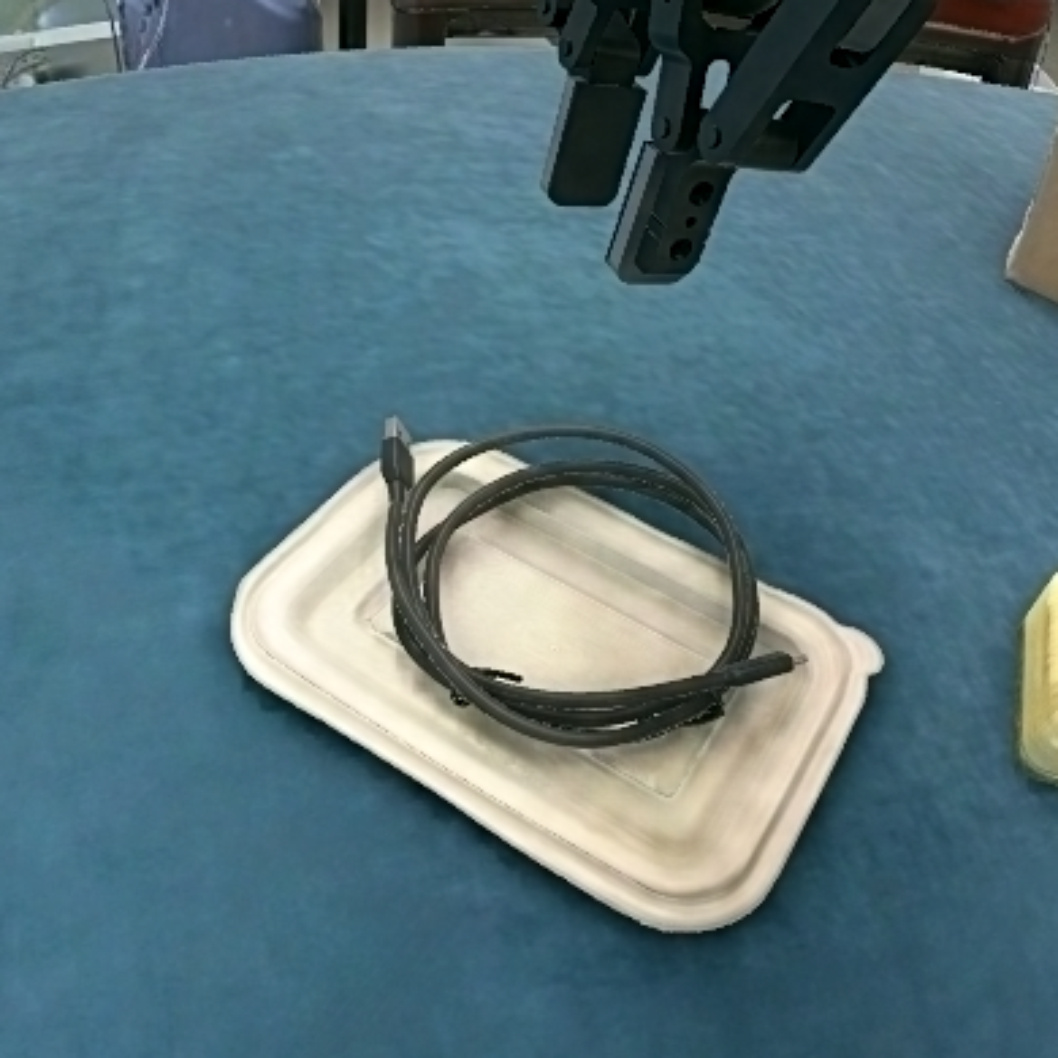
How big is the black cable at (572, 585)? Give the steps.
Real size ≈ 11.4 cm
Opposite edges: (388, 580), (756, 590)
Apparent size = √((756 - 388)² + (590 - 580)²) = 368 px
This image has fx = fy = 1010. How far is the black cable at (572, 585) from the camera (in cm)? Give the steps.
Depth = focal length · real size / apparent size = 1010 · 11.4 / 368 = 31.3 cm
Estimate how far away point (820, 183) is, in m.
0.563
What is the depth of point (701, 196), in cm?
22.7
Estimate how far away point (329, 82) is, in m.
0.615
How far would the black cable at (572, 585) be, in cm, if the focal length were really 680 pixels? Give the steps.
Depth = focal length · real size / apparent size = 680 · 11.4 / 368 = 21.1 cm
